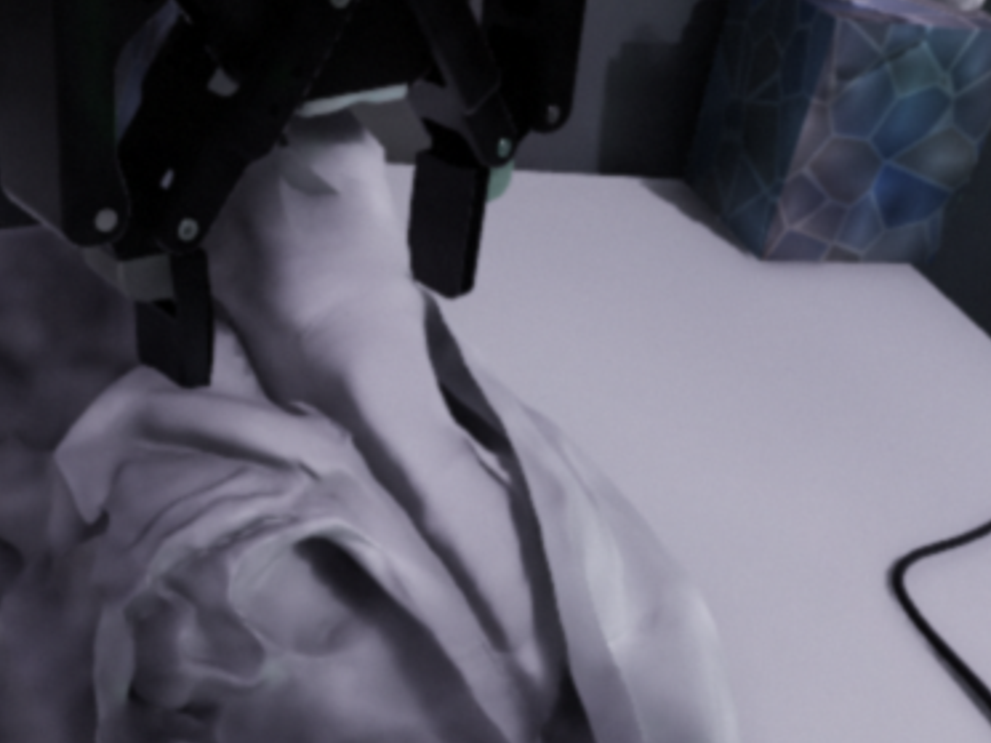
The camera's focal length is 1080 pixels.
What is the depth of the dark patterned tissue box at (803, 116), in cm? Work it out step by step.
Real size ≈ 14.5 cm
Edges: (706, 91), (974, 162)
Size in pixels = √((974 − 706)² + (162 − 91)²) = 277 px
Depth = focal length × real size ÷ size in pixels = 1080 × 14.5 ÷ 277 = 56.5 cm
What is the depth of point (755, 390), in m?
0.458
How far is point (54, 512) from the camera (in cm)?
24.1
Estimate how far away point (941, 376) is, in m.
0.487
